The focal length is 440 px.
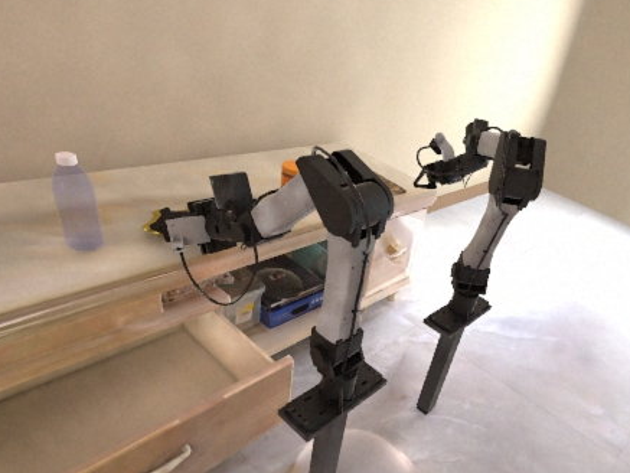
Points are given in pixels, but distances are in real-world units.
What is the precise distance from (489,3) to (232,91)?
1.387 metres

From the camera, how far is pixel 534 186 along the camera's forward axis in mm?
830

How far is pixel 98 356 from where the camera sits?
116.1 centimetres

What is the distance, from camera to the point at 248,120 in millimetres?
1534

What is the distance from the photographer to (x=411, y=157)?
2211mm

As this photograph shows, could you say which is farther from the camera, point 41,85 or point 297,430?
point 41,85

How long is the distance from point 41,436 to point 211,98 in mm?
960

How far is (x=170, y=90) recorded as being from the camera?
4.410 feet

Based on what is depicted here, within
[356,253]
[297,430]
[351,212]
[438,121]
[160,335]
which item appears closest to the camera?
[351,212]

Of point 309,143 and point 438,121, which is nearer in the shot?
point 309,143

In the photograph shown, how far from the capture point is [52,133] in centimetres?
121.3

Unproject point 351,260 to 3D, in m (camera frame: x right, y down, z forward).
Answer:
(0.057, 0.037, 0.642)

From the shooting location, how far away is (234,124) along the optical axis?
4.946 ft

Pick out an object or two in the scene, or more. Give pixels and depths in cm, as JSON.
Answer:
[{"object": "blue flat box", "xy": [281, 313], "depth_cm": 134.2}, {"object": "translucent purple bottle", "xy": [80, 228], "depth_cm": 93.4}]

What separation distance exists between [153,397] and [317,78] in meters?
1.148

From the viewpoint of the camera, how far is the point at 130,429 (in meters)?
0.995

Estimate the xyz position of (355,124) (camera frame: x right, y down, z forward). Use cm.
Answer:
(18.2, -43.8, 185.5)

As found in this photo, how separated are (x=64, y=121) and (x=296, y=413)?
0.909 metres
